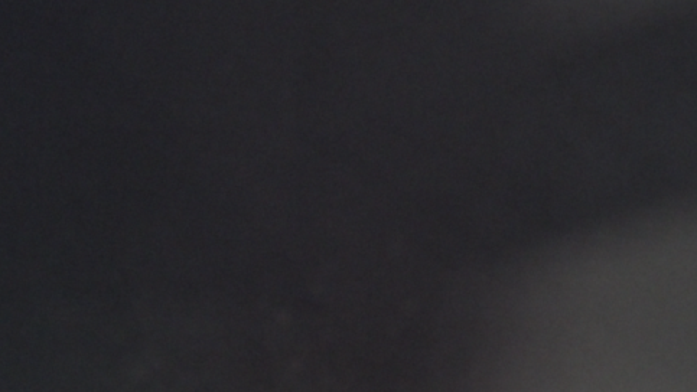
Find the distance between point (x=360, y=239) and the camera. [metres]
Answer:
0.114m
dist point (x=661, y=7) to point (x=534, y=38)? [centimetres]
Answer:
0.8cm
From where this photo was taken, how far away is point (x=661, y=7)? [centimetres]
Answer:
10.8cm
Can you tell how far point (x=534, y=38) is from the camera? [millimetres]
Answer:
109mm
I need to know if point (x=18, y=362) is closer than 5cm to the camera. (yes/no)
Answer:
no
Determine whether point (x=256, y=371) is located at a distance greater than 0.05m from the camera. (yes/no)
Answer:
yes
